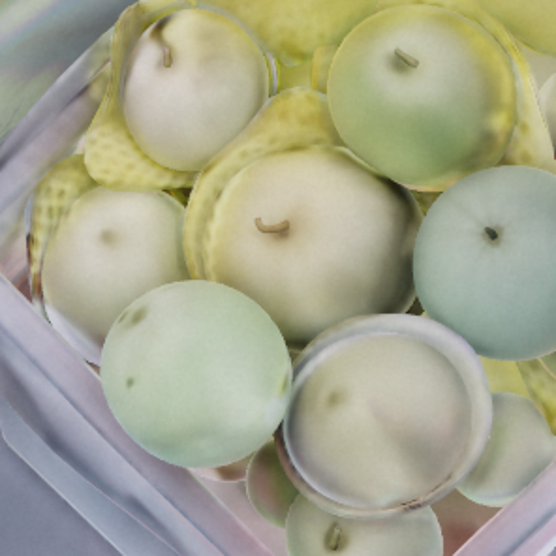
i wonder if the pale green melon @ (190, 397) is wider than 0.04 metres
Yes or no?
Yes.

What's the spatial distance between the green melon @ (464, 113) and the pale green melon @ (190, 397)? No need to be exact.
0.2 metres.

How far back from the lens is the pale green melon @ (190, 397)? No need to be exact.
1.5 metres.

